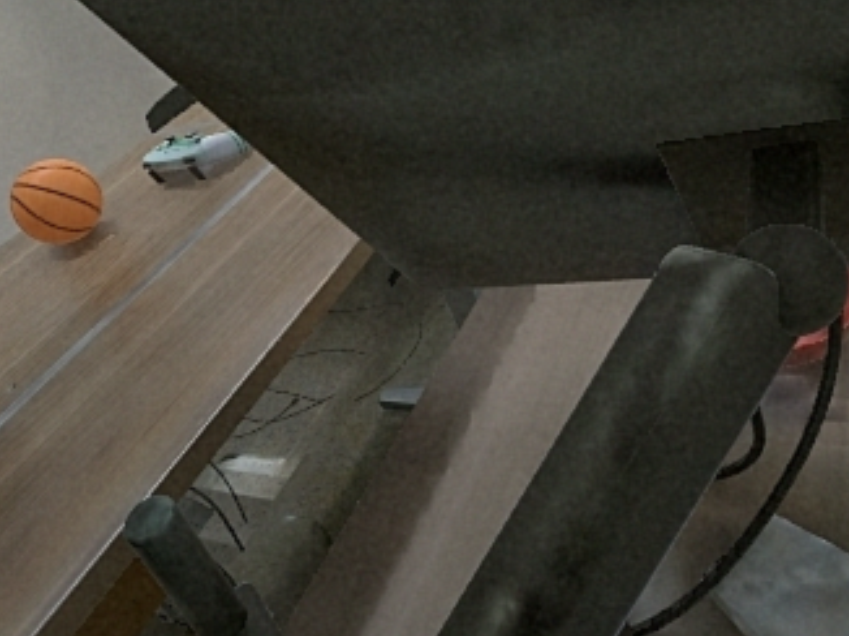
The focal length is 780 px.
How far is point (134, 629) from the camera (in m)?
1.408
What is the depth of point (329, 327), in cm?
238.0
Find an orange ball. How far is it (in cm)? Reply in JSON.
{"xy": [53, 212], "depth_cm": 102.2}
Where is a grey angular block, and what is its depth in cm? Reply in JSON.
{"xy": [790, 574], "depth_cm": 49.0}
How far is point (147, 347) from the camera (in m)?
0.741
